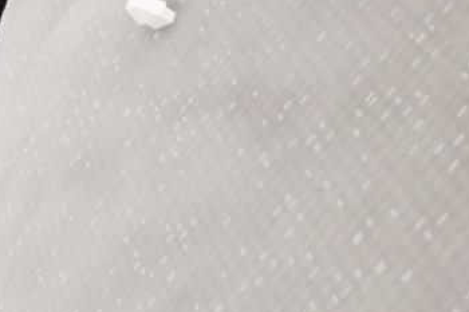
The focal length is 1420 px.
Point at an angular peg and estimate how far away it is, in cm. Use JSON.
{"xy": [141, 11], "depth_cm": 83.6}
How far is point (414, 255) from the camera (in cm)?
56.5
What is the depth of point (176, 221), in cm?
73.1
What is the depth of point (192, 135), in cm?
75.7
